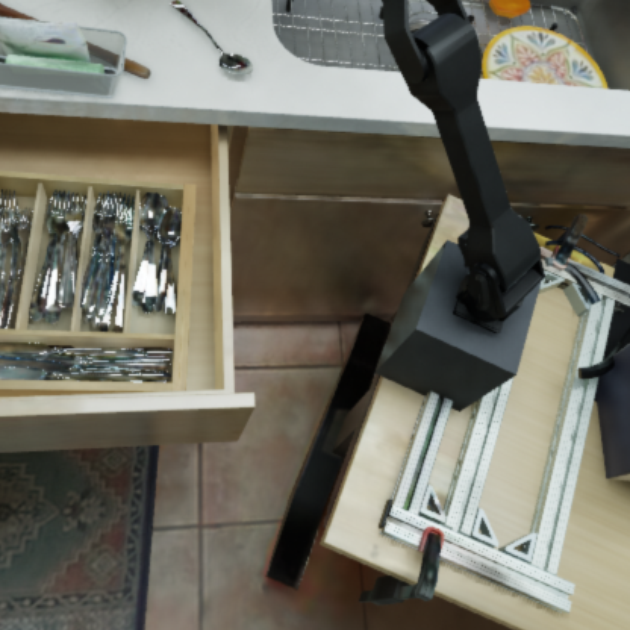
depth at the cutlery trays @ (29, 256):
41.1 inches.
pixel (500, 586) z distance from camera:
41.8 inches.
depth at pixel (253, 121):
40.8 inches.
depth reading for pixel (352, 476):
42.4 inches.
which farther pixel (527, 415) or pixel (377, 277):
Pixel (377, 277).
